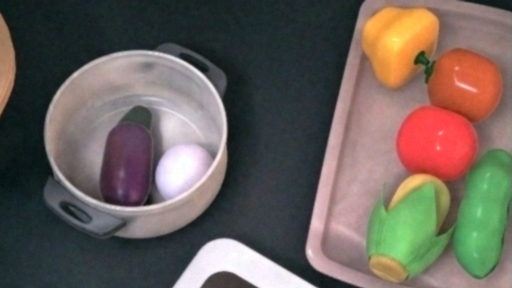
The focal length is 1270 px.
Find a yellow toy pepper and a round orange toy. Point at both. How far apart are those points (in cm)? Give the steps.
Yellow toy pepper: pixel (397, 34), depth: about 81.3 cm
Round orange toy: pixel (472, 78), depth: about 80.5 cm
Difference in the image plane: about 5.5 cm
Depth difference = 81.3 - 80.5 = 0.8 cm
Straight-line distance = sqrt(difference in the image plane^2 + depth difference^2) = sqrt(5.5^2 + 0.8^2) = 5.6 cm
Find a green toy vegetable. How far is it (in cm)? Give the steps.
Position in the image: (485, 200)
Opposite edges: (459, 208), (508, 217)
Size in the image = sqrt((508 - 459)^2 + (217 - 208)^2) = 50 px
Physical size: about 3.1 cm
Distance = focal length * physical size / size in the image = 1270 * 3.1 / 50 = 78.7 cm
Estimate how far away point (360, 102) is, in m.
0.847
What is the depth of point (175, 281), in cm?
80.1
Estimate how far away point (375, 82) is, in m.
0.854
